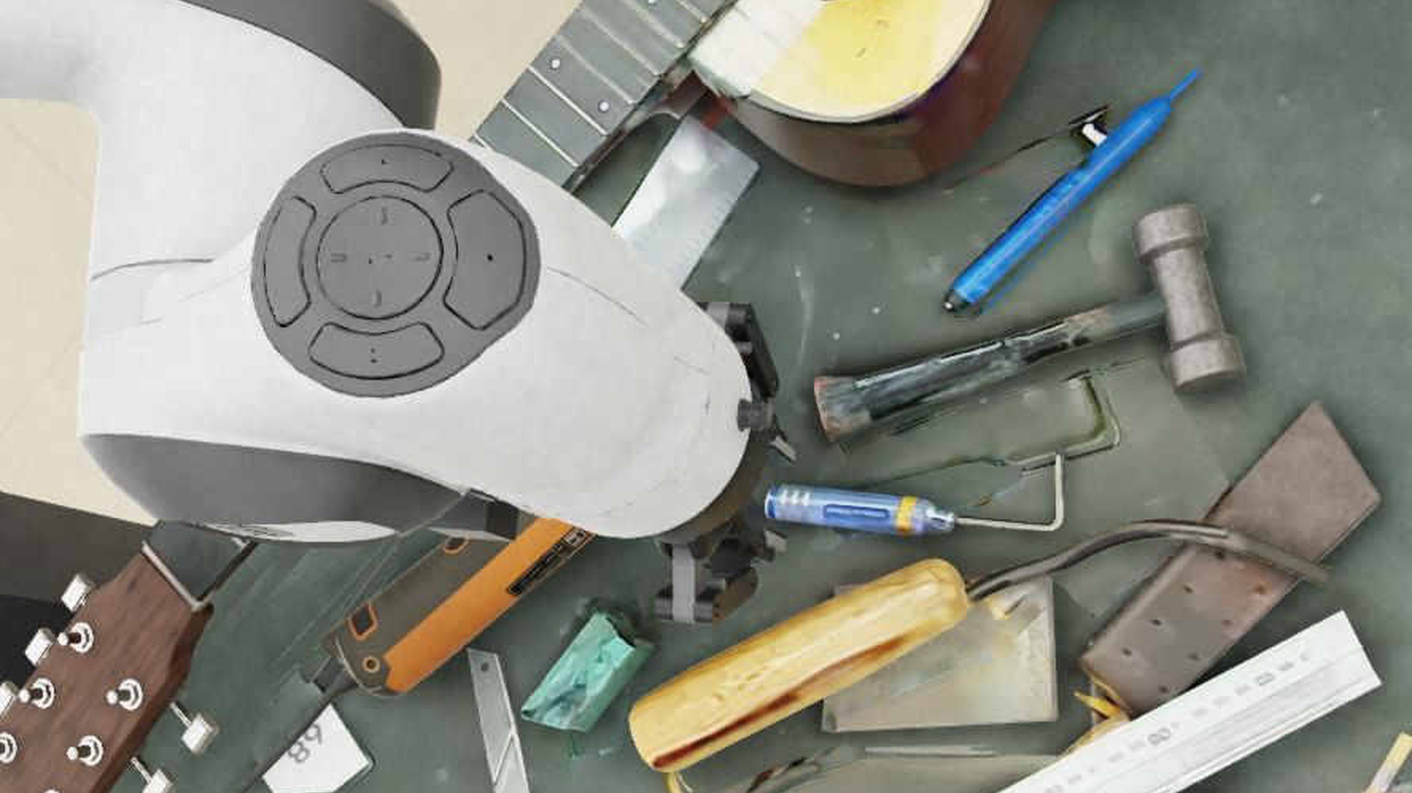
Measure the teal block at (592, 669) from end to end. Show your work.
Actual size: about 6.3 cm
Opposite edges: (548, 724), (632, 621)
Size in the image = sqrt((632 - 548)^2 + (724 - 621)^2) = 133 px
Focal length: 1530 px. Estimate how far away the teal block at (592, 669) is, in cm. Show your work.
Depth = focal length * actual size / size in the image = 1530 * 6.3 / 133 = 72.5 cm
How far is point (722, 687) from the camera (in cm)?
67.5
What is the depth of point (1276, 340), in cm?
69.0
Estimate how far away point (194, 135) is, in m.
0.43
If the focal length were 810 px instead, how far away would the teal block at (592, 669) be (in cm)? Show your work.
Depth = focal length * actual size / size in the image = 810 * 6.3 / 133 = 38.4 cm
